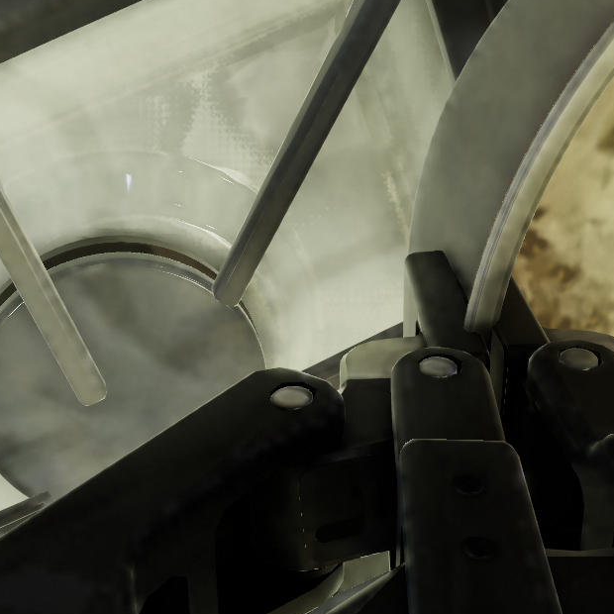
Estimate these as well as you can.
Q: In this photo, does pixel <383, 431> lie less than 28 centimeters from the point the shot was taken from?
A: Yep.
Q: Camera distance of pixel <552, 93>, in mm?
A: The depth is 140 millimeters.
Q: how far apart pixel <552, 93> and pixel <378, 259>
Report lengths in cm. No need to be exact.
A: I'd say 17 centimeters.
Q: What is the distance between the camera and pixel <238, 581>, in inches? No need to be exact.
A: It's roughly 5 inches from the lens.
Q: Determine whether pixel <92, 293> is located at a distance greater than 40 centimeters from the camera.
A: Nope.
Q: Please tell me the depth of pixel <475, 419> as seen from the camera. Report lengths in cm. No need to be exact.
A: About 12 centimeters from the camera.
